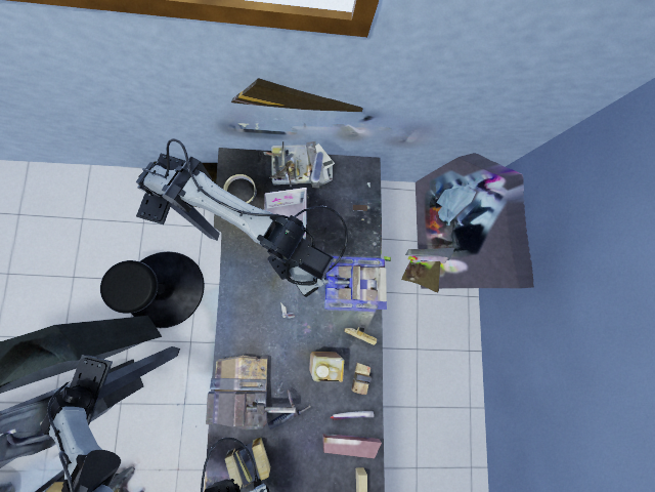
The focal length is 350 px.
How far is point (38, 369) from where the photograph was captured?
108.9 centimetres

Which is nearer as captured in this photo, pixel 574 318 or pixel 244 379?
pixel 244 379

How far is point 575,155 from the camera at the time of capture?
4.516 ft

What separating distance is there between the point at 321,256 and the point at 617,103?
122.6 centimetres

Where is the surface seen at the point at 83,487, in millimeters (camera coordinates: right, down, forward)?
(-410, 405, 591)

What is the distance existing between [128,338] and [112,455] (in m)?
0.868

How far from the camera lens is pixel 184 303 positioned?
5.932 feet

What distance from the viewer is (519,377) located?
166.3 cm

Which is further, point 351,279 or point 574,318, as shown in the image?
point 574,318

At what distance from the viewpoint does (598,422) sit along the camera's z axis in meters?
1.243

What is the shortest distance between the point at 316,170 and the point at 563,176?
1048mm

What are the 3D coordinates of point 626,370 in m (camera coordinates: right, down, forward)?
(0.975, 0.405, 1.146)

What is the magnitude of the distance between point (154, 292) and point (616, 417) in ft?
5.633

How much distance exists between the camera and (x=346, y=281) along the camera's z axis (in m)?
1.058

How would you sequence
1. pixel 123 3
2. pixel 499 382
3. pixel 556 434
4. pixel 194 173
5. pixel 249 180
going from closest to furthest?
pixel 194 173 → pixel 123 3 → pixel 249 180 → pixel 556 434 → pixel 499 382

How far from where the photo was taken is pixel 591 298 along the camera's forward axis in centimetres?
128.8

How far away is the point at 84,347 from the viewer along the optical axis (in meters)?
1.185
